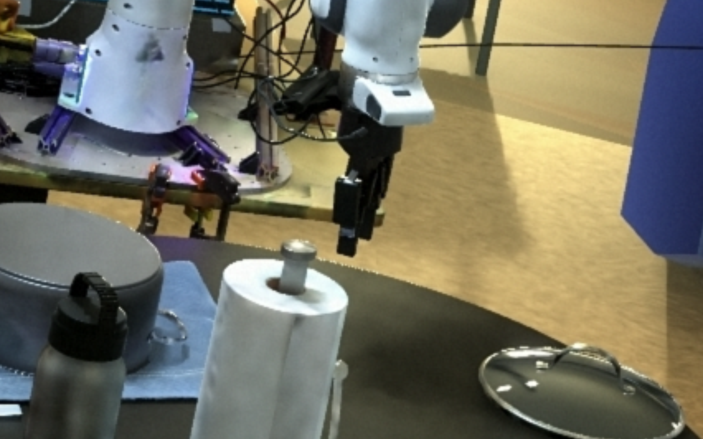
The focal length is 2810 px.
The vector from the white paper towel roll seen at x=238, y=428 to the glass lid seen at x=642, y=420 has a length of 0.7 m.
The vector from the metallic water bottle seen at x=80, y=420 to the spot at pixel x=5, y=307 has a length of 0.4 m.
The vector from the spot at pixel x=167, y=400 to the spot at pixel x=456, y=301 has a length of 0.6 m.
